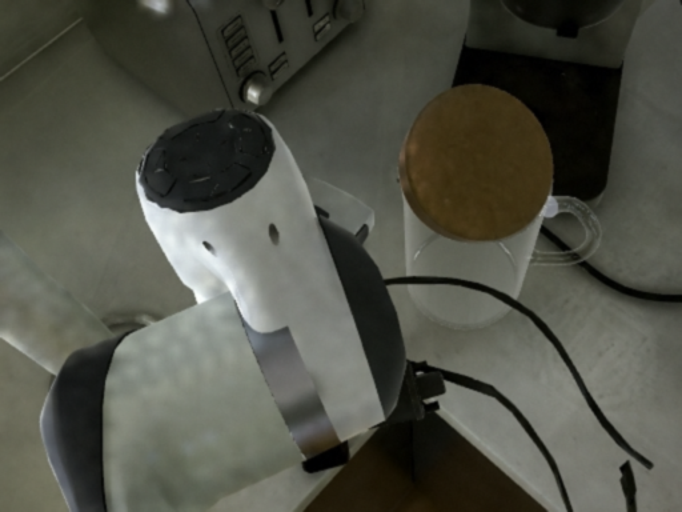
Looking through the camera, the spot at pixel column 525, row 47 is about 0.780 m away.
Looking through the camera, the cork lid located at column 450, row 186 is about 0.516 m away.
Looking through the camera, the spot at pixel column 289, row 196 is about 0.350 m away.
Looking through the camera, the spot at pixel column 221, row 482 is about 0.341 m away.
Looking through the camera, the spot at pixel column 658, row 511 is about 0.620 m away.
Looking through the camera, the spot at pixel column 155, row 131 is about 0.845 m away.
